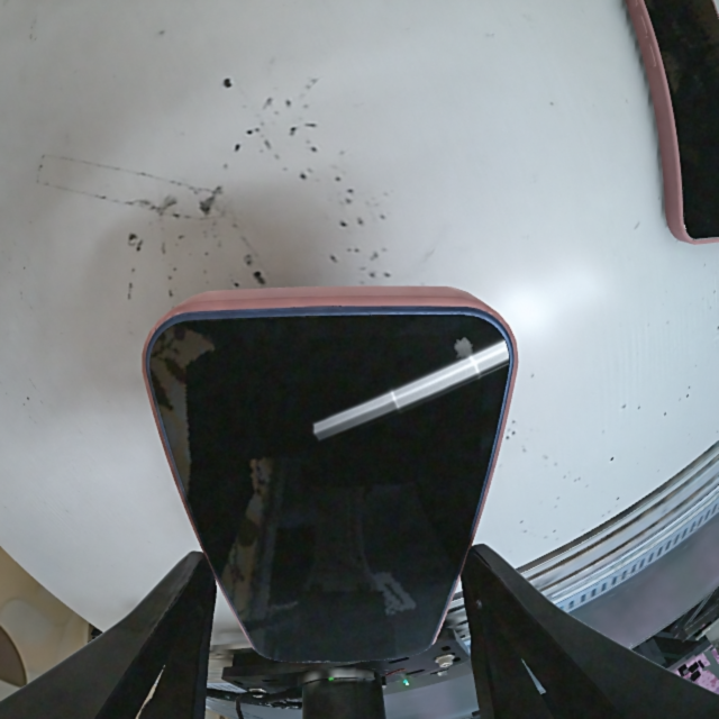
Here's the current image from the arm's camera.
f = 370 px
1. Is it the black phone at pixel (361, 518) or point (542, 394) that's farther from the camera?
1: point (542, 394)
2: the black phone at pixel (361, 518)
1
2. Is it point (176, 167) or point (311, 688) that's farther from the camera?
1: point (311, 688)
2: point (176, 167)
1
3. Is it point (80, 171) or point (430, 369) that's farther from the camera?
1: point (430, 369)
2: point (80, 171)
2
